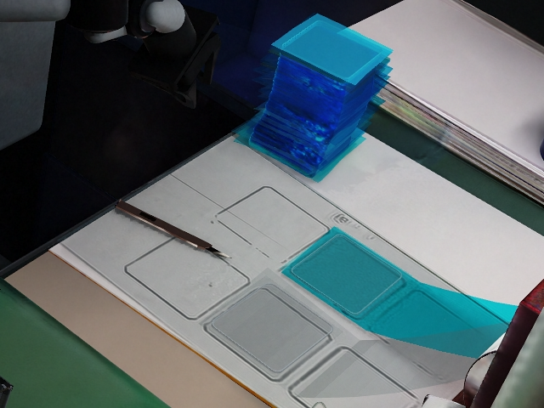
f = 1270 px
Between the reddish-brown film dispenser at <485, 337> and the teal filmed panel at <337, 275>, the lens is nearest to the reddish-brown film dispenser.
Weighing the translucent grey panel at <278, 325> against the point at <400, 29> for camera distance, the nearer is the translucent grey panel at <278, 325>.
Comparing how far the point at <56, 327> and the point at <298, 150> are from the camera, the nearer is the point at <56, 327>.
From the camera's viewpoint, the farther of the point at <186, 374> and the point at <57, 53> is the point at <57, 53>.
The front-to-back separation from the brown craft knife at <172, 232> back to the point at <66, 154> is 0.7 meters.
Between the point at <57, 53> and the reddish-brown film dispenser at <485, 337>, the distance is 2.1 meters.
The straight-line distance between the brown craft knife at <172, 232> and the translucent grey panel at <278, 325> is 0.2 meters.
The actual distance between the point at <56, 327> and the teal filmed panel at <337, 275> is close to 0.5 meters.
